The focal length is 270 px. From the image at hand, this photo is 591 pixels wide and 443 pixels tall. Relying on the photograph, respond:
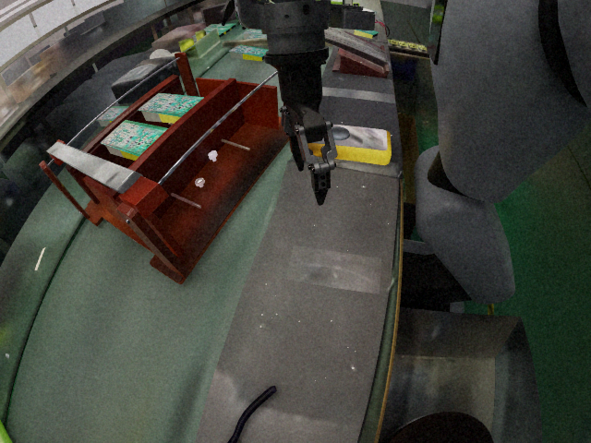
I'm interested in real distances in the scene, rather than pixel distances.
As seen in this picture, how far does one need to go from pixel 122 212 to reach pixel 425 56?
6.977 ft

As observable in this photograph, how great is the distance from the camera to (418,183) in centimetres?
47.7

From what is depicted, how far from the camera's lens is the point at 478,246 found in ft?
1.445

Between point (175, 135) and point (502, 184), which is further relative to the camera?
point (175, 135)

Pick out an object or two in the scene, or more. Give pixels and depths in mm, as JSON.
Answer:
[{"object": "grey ribbed slab", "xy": [368, 51], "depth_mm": 720}, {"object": "yellow-edged rectangular block", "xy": [349, 144], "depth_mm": 481}, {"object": "red rack", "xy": [187, 213], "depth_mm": 450}]

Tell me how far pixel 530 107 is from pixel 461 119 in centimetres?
9.0

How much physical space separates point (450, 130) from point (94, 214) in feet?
2.154

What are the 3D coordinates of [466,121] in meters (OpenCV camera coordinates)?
(0.190, -0.111, 0.244)

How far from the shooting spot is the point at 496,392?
431 millimetres

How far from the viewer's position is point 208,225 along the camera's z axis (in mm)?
434

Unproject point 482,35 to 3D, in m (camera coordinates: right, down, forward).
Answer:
(0.164, -0.163, 0.157)

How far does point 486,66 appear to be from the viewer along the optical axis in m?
0.173

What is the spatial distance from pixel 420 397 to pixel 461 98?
1.910ft

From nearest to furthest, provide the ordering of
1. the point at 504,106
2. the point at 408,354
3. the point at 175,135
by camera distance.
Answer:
the point at 504,106 < the point at 175,135 < the point at 408,354

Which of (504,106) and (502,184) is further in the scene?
(502,184)

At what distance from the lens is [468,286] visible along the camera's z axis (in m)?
0.578

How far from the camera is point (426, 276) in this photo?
0.727 metres

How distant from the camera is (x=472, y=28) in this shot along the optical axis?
0.164 meters
